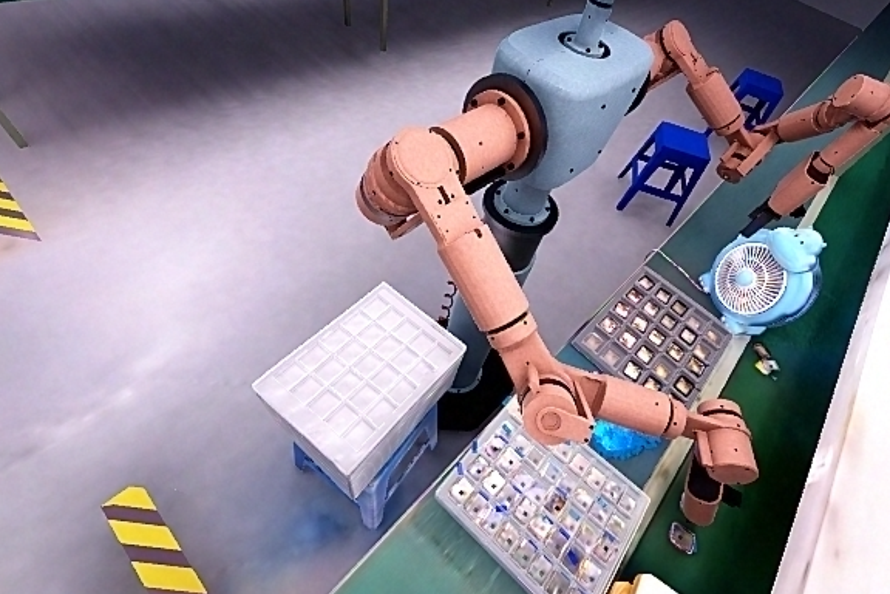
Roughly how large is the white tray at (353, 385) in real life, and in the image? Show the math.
Real size ~ 39.3 cm
Opposite edges: (299, 431), (416, 306)
Size in pixels = sqrt((416 - 299)**2 + (431 - 306)**2) = 171 px
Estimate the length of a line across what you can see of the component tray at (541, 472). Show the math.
Real size ~ 27.1 cm
Opposite edges: (507, 566), (599, 455)
Size in pixels = sqrt((599 - 507)**2 + (566 - 455)**2) = 144 px
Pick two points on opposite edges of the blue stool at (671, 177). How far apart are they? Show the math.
Real size ~ 41.4 cm
Opposite edges: (634, 156), (692, 190)
Size in pixels = sqrt((692 - 634)**2 + (190 - 156)**2) = 67 px
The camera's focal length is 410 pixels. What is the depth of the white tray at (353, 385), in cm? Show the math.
Distance from the camera = focal length * real size / size in pixels = 410 * 39.3 / 171 = 94.2 cm
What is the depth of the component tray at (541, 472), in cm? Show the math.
Distance from the camera = focal length * real size / size in pixels = 410 * 27.1 / 144 = 77.2 cm
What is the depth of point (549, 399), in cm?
47.9
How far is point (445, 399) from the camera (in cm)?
162.5
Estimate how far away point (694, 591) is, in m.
0.755
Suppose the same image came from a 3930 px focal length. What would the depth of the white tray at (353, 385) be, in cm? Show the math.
Distance from the camera = focal length * real size / size in pixels = 3930 * 39.3 / 171 = 903.2 cm
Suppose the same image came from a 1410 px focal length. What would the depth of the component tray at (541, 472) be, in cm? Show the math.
Distance from the camera = focal length * real size / size in pixels = 1410 * 27.1 / 144 = 265.4 cm
